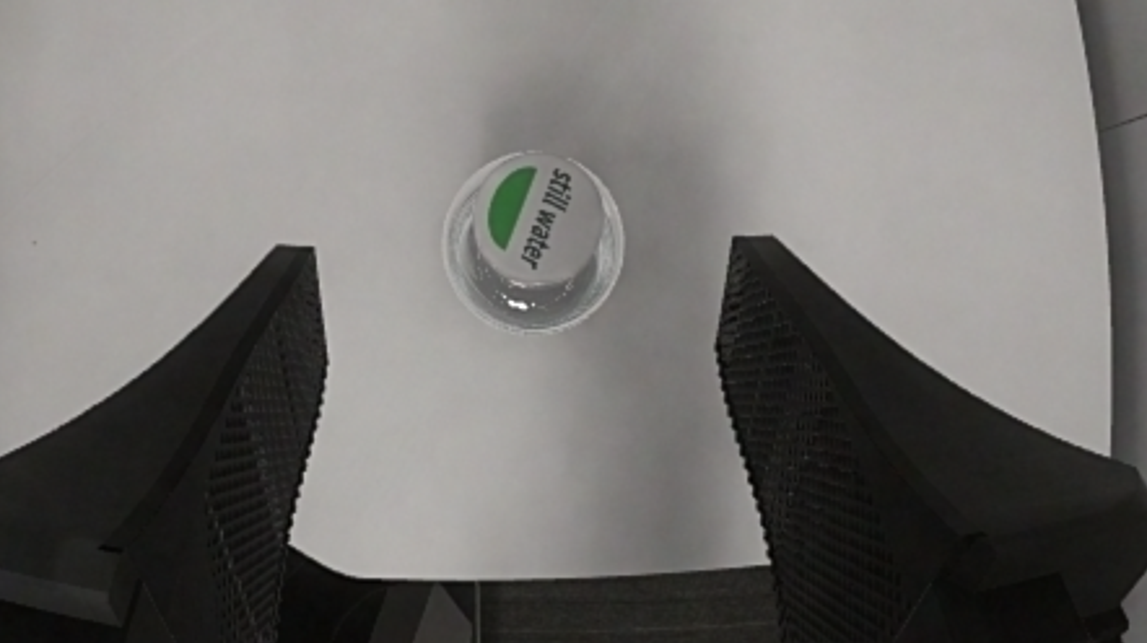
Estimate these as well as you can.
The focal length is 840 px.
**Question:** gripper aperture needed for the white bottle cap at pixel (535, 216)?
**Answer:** 1.2 inches.

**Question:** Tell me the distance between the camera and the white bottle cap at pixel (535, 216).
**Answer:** 7.6 inches.

